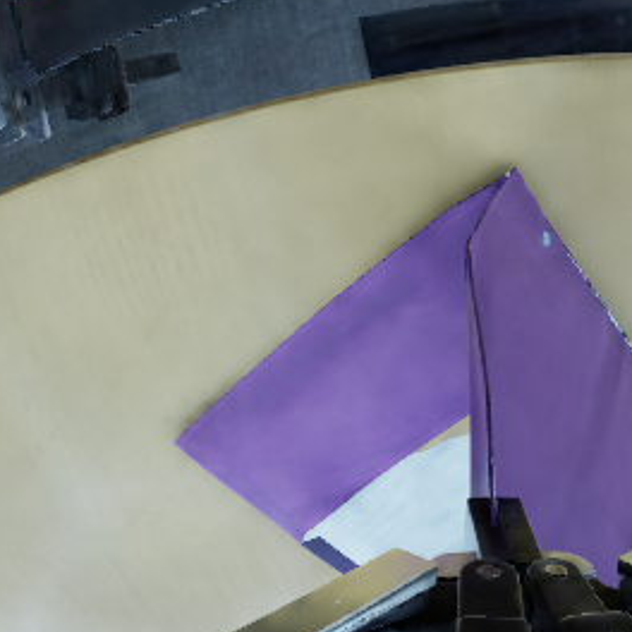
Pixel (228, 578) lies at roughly 0.43 metres from the camera.
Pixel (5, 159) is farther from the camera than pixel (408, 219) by 0.77 metres.
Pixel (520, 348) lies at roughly 0.24 metres from the camera.
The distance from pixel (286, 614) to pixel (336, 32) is 0.97 metres.
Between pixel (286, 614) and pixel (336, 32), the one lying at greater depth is pixel (336, 32).
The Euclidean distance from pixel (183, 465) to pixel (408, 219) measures 0.20 metres.
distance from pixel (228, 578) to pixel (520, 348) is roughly 0.29 metres
